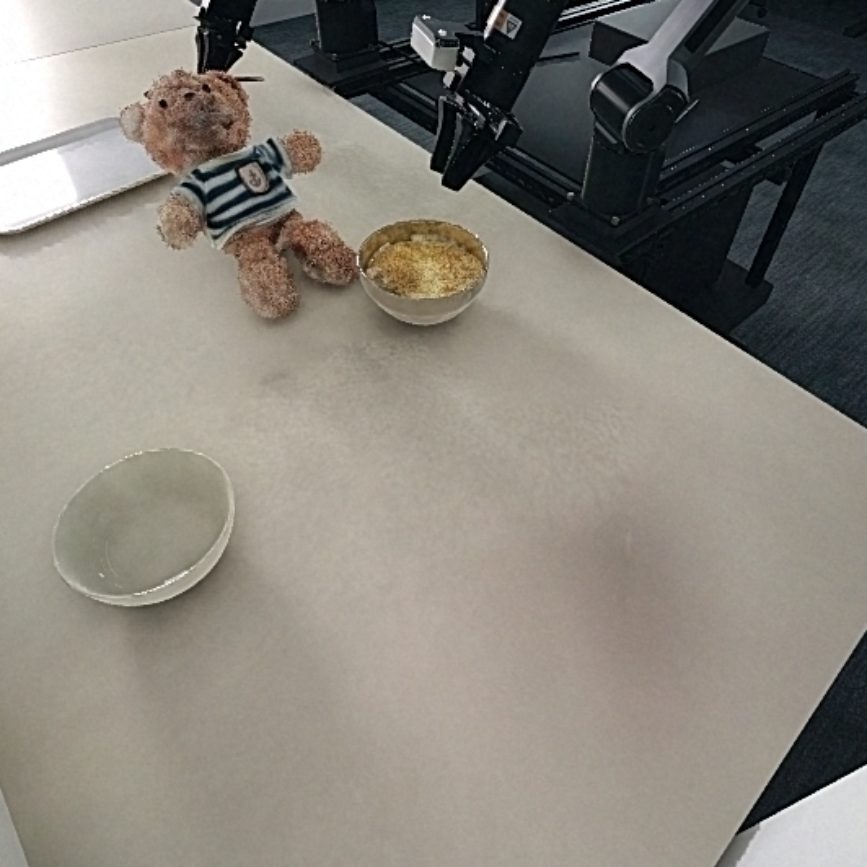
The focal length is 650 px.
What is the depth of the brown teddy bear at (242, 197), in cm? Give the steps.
True size ≈ 27.7 cm
Edge pixels: (199, 75), (285, 316)
Size in pixels = sqrt((285 - 199)^2 + (316 - 75)^2) = 256 px
Depth = focal length * true size / size in pixels = 650 * 27.7 / 256 = 70.3 cm
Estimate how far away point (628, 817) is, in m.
0.409
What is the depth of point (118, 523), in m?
0.510
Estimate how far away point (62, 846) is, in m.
0.383
